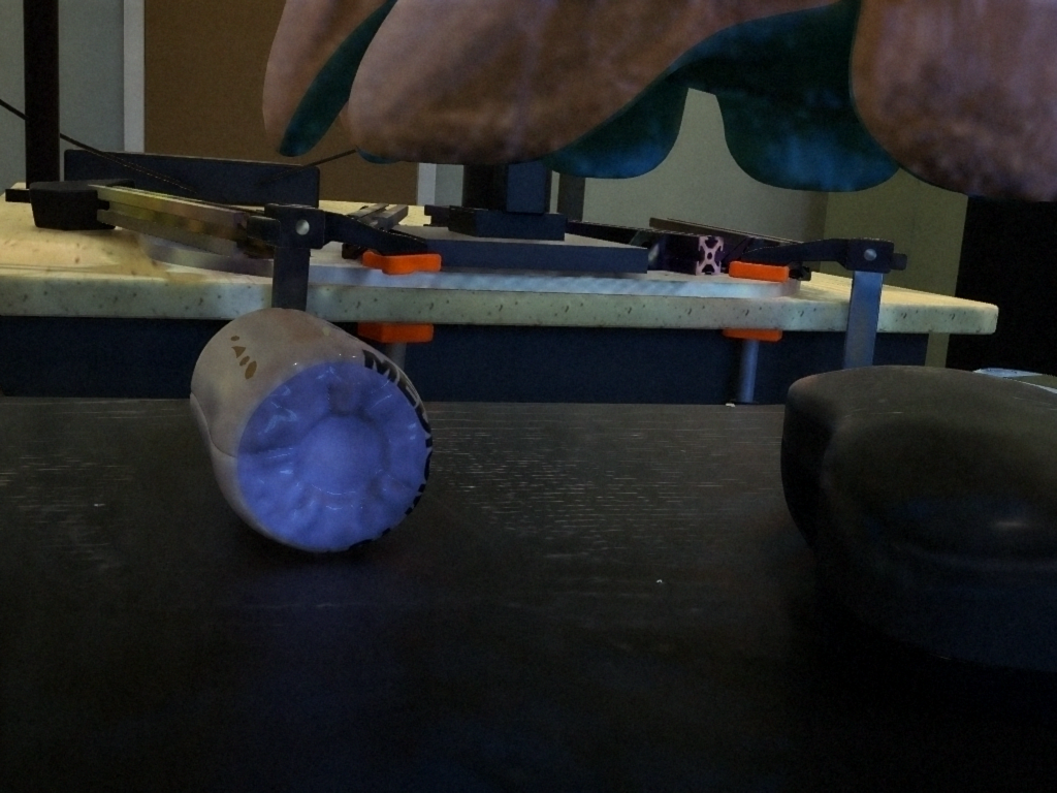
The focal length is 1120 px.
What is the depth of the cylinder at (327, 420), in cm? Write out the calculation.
True size: about 5.0 cm
Edges: (211, 465), (414, 387)
Apparent size = sqrt((414 - 211)^2 + (465 - 387)^2) = 217 px
Depth = focal length * true size / apparent size = 1120 * 5.0 / 217 = 25.8 cm
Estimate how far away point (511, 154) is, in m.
0.128
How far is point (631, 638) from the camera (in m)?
0.230
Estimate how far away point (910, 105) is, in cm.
12.9
